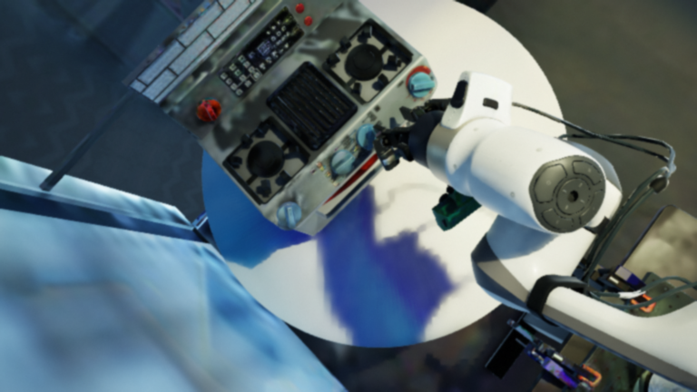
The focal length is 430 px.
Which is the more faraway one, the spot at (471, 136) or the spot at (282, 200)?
The spot at (282, 200).
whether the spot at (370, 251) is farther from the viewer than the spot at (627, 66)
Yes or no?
No.
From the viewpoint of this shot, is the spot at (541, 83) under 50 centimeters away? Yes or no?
No.
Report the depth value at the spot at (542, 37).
217.4 centimeters.
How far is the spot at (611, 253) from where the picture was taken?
193.1 centimeters.
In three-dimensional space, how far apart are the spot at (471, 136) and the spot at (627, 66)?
211.2 centimeters.
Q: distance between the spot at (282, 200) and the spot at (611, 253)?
179.5 centimeters.
